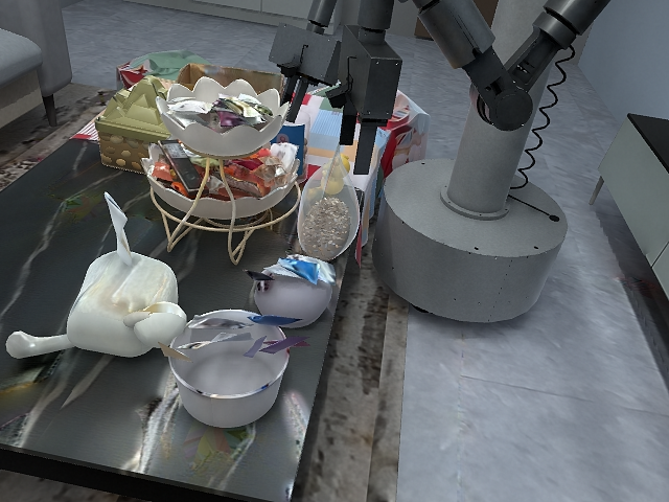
Operator: depth of the white rounded container at (129, 327)
Robot: 28.3in
Operator: Check which of the white upright strip at (121, 249) and the cream wire tier stand at (233, 212) is farther from the camera.
Robot: the cream wire tier stand
Operator: distance from camera to the pale purple sachet at (255, 347)?
Robot: 27.0in
Operator: Give the depth of the white scalloped bowl at (194, 135) relative to the camera.
Robot: 30.9in
Operator: Determine whether the surface at (148, 327) is positioned farther from the camera than the surface at (536, 265).
Robot: no
Operator: How far does the camera sit from the surface at (116, 319)?
Robot: 28.2in
Operator: depth from camera for the surface at (389, 69)
Robot: 28.4in
